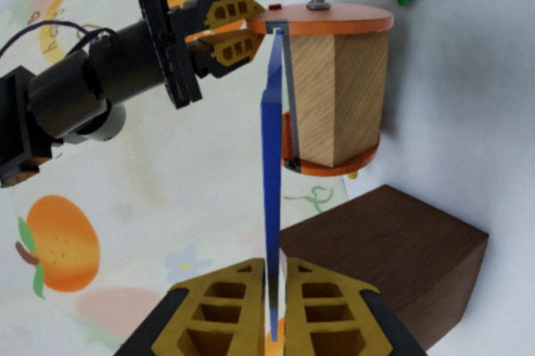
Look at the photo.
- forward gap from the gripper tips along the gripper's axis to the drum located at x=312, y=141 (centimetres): 15.3
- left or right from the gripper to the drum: right
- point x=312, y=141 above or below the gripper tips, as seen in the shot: above
